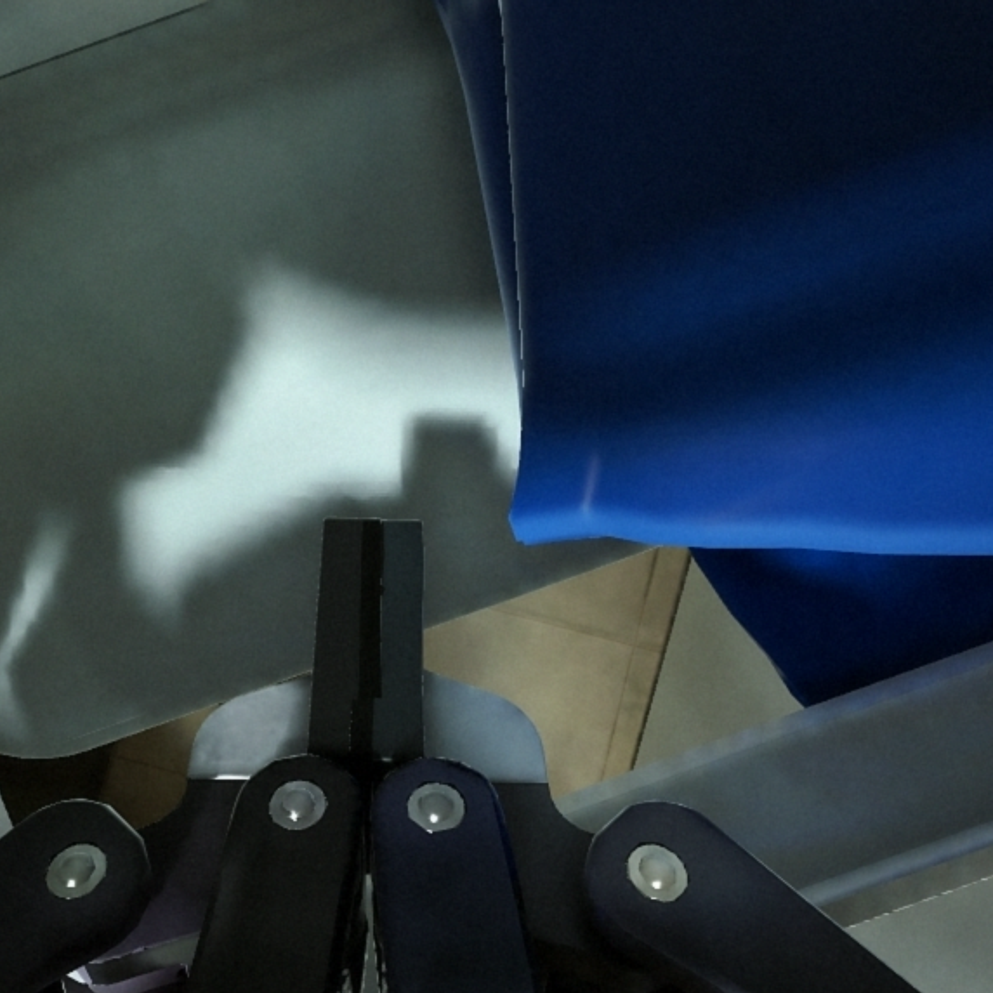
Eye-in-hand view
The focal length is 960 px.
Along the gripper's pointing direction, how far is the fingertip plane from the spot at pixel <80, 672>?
1.5 cm
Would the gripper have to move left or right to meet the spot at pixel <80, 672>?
left
